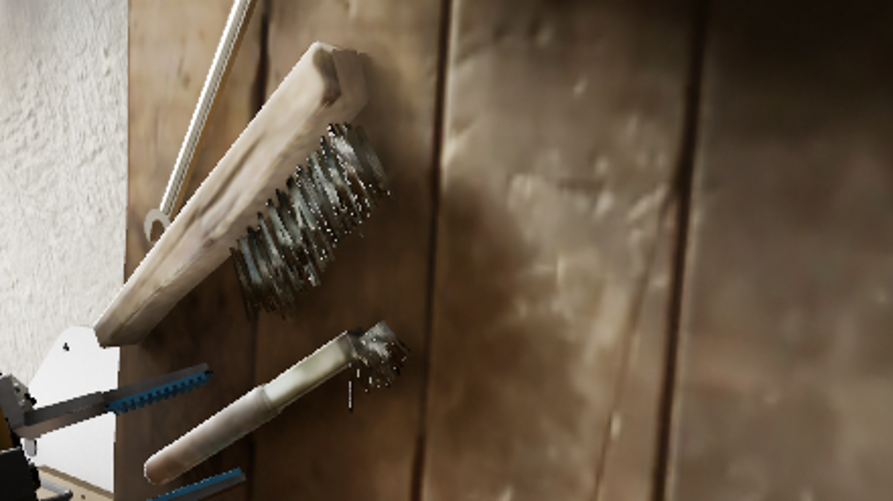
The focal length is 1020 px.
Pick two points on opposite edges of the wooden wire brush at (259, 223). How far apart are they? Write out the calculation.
True size ≈ 6.4 cm
Endpoints: (205, 181), (312, 265)
Apparent size = √((312 - 205)² + (265 - 181)²) = 136 px
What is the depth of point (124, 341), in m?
0.539
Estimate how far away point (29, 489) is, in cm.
42.4
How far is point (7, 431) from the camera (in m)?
0.457
